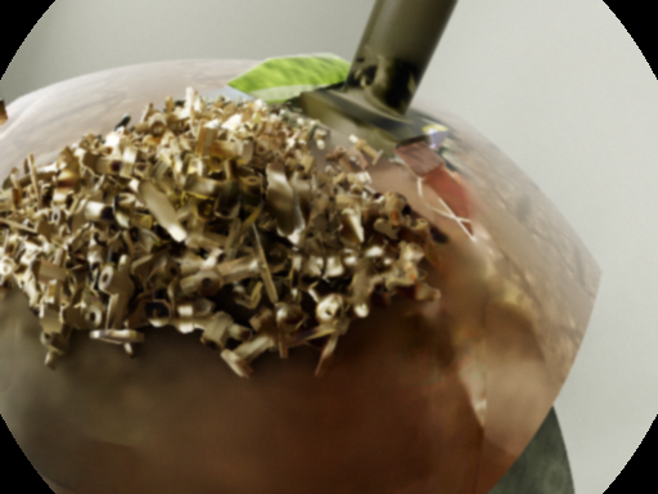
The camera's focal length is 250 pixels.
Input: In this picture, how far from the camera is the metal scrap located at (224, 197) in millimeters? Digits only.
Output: 127
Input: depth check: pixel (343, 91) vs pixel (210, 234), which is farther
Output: pixel (343, 91)
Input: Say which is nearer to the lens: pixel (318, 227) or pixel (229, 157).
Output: pixel (229, 157)
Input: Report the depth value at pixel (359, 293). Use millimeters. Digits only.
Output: 161
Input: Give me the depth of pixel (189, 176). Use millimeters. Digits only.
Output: 118
